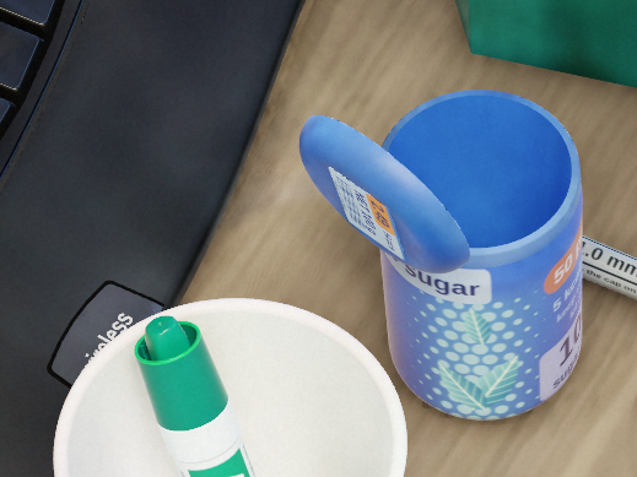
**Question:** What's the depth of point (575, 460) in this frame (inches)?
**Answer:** 35.5 in

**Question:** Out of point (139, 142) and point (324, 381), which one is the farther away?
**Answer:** Point (139, 142)

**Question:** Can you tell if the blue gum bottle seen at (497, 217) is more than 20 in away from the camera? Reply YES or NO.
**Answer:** YES

